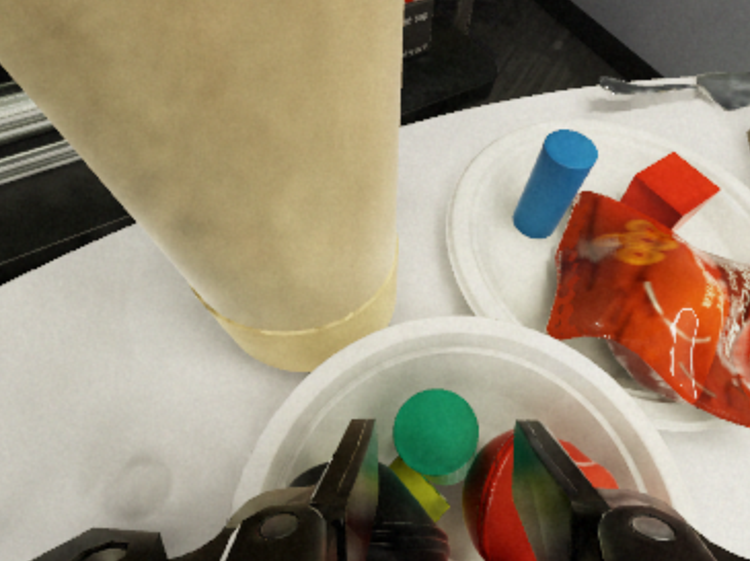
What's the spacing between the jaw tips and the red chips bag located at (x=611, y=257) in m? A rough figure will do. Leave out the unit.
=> 0.16
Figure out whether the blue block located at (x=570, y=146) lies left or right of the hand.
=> right
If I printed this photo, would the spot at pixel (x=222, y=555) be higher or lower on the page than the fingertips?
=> lower
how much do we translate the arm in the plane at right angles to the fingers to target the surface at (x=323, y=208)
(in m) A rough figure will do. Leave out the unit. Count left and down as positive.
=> [0.03, -0.06]
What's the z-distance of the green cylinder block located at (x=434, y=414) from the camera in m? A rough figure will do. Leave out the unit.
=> 0.14
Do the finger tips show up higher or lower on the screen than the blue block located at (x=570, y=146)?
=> lower
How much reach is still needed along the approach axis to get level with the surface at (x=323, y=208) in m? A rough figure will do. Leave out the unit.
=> 0.02
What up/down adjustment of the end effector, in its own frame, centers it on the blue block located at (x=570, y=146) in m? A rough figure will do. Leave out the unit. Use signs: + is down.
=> -0.11
